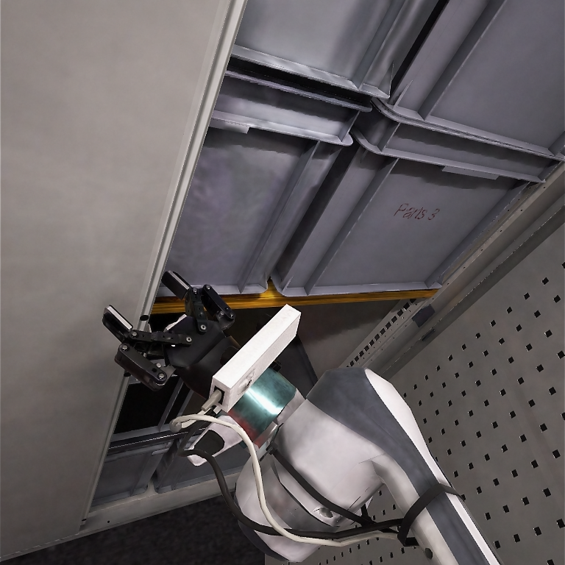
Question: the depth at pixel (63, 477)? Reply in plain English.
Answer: That's 843 millimetres.

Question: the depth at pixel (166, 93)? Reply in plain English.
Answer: That's 320 millimetres.

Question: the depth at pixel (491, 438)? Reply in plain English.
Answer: That's 681 millimetres.

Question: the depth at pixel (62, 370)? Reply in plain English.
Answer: That's 554 millimetres.

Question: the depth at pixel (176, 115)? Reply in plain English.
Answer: That's 336 millimetres.

